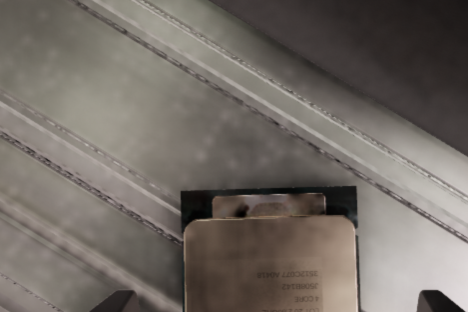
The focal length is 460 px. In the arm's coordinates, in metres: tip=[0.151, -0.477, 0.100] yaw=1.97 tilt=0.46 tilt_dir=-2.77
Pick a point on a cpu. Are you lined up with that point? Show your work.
Cpu: at (261, 278)
Going straight down, the gripper lands at: (278, 299)
Error right in the image ≈ -0.003 m
Error up in the image ≈ 0.005 m
Image right, in the arm's axes = (cos(yaw), sin(yaw)) = (cos(1.97), sin(1.97)) = (-0.389, 0.921)
Image up, in the arm's axes = (-sin(yaw), cos(yaw)) = (-0.921, -0.389)
Move = error right · image right + error up · image up = -0.003 · (-0.389, 0.921) + 0.005 · (-0.921, -0.389) = (-0.003, -0.005) m
Goal = tip + move = (0.151, -0.477) + (-0.003, -0.005) = (0.148, -0.482) m
Length of the move = √((-0.003)² + (-0.005)²) = 0.006 m
Lined up (within 0.02 m)? 0.006 < 0.02, so yes
